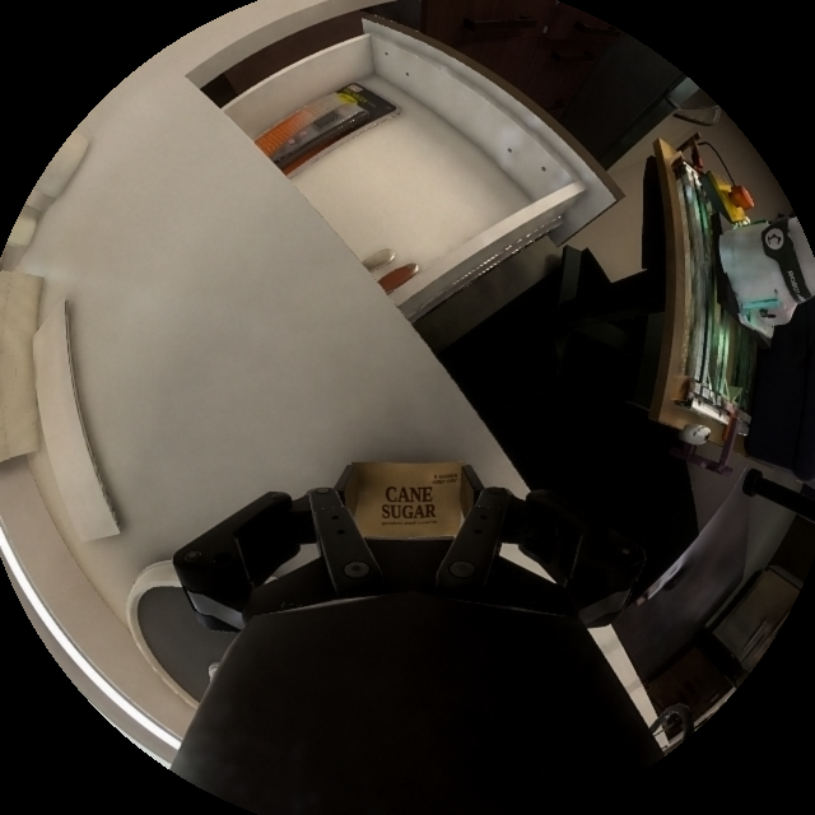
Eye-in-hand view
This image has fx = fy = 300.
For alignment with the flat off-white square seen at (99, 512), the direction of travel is left.
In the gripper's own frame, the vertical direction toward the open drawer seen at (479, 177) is up.
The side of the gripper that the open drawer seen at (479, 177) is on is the right.
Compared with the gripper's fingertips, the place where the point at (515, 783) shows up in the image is lower.
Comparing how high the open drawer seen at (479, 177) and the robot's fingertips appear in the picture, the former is higher.
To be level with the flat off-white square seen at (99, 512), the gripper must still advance 0.5 cm.
